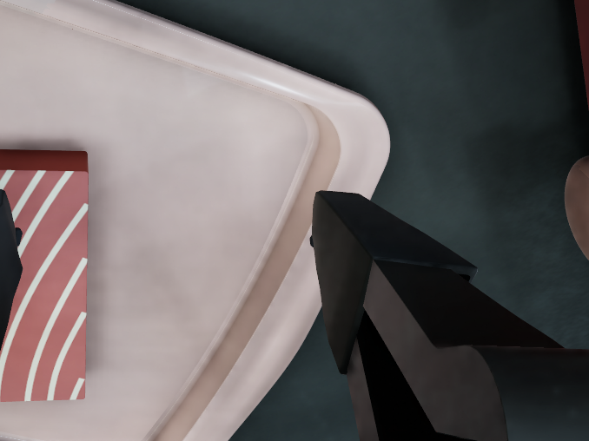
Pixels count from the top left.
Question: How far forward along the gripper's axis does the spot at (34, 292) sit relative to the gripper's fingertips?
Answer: 4.8 centimetres.

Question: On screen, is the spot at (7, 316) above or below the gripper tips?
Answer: Below.

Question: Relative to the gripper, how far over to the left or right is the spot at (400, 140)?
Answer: Right: 5.7 centimetres.

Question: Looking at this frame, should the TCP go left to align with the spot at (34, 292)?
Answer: Yes.

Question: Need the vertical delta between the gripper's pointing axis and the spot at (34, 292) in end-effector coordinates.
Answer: Down: 4.8 centimetres.

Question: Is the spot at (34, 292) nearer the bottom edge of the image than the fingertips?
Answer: Yes.

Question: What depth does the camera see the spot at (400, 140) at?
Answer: 23.7 centimetres.

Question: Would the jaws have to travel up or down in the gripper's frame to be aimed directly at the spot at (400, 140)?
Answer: Down.

